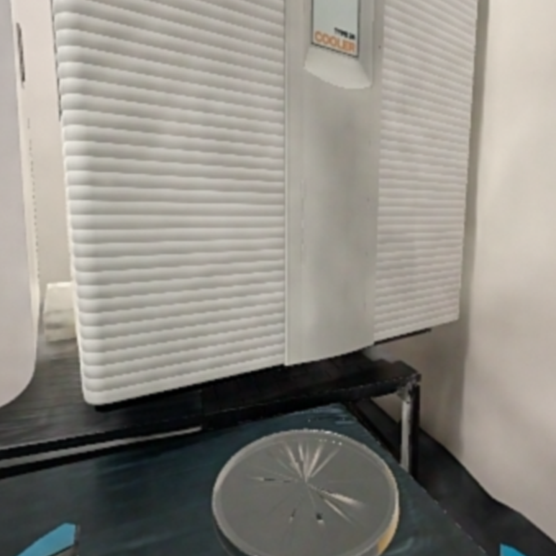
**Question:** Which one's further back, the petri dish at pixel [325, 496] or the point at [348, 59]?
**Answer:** The point at [348, 59].

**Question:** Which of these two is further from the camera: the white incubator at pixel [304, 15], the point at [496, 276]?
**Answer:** The point at [496, 276].

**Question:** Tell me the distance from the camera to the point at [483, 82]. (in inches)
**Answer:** 13.6 inches.

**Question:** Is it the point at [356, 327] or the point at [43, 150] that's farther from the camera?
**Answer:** The point at [43, 150].

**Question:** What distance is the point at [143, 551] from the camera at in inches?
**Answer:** 7.1 inches.

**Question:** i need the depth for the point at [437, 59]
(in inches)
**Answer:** 12.0 inches.

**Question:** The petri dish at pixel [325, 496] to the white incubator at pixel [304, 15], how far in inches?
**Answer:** 11.3 inches.

